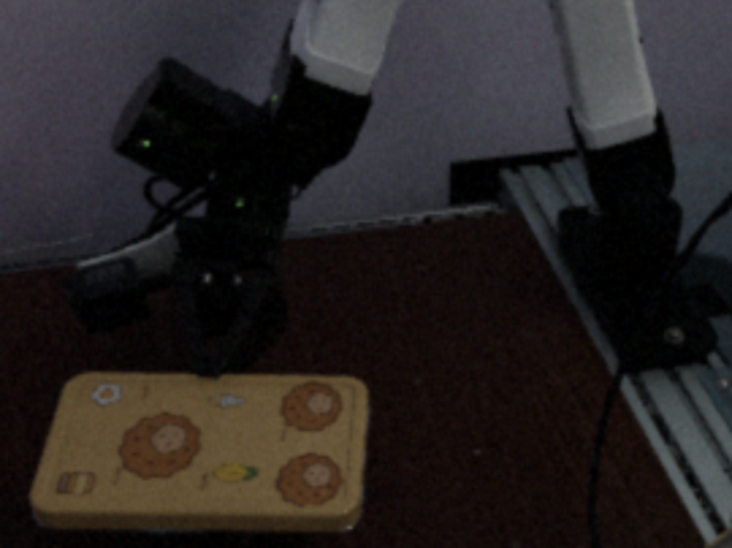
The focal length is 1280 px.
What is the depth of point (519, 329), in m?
1.007
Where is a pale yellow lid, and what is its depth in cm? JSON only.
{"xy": [98, 476], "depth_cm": 75.7}
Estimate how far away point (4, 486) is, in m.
0.856
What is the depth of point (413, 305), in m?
1.025
